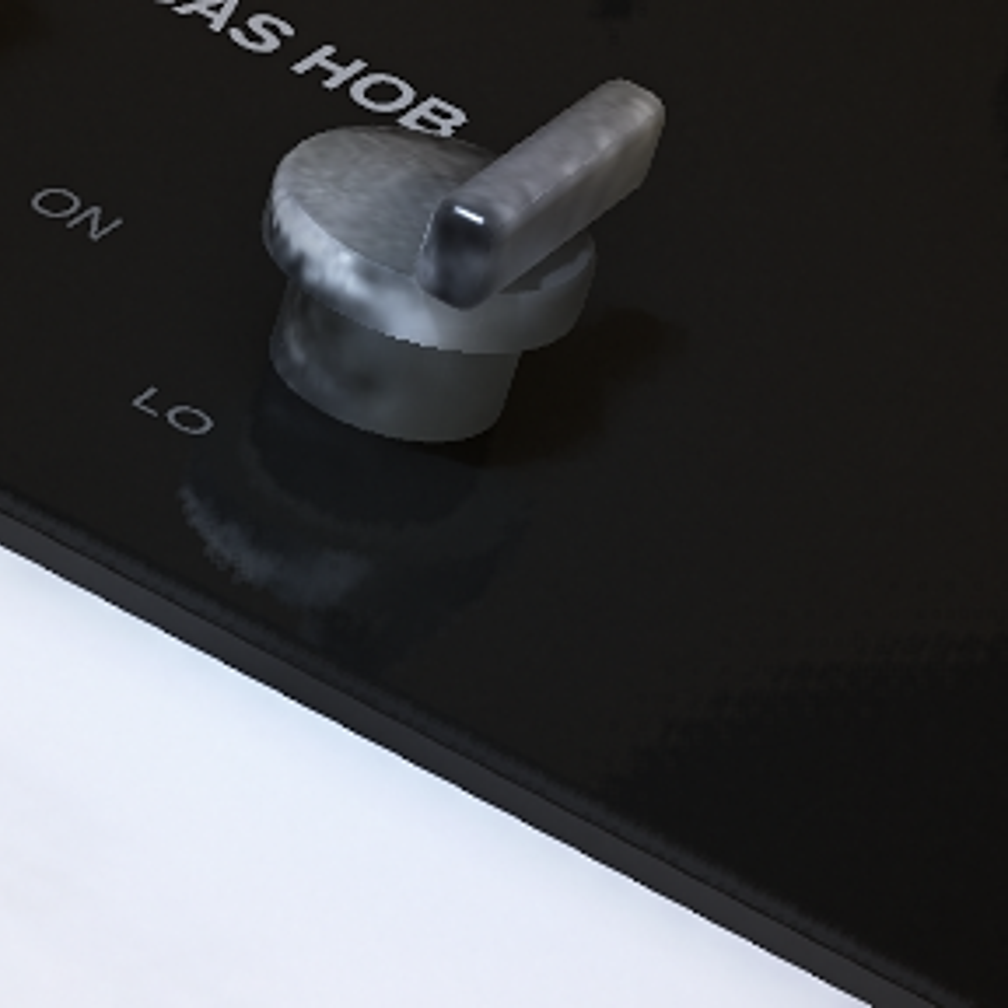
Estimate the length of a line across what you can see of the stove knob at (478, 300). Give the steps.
Real size ≈ 3.4 cm
Endpoints: (450, 136), (499, 416)
Size in the image = sqrt((499 - 450)^2 + (416 - 136)^2) = 284 px
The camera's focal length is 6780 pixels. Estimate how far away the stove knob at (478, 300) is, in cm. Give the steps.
Depth = focal length * real size / size in the image = 6780 * 3.4 / 284 = 81.2 cm
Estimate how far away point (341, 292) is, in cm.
76.2
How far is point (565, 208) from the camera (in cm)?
76.8
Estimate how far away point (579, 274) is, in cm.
77.0
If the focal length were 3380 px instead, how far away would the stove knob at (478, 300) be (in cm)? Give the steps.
Depth = focal length * real size / size in the image = 3380 * 3.4 / 284 = 40.5 cm
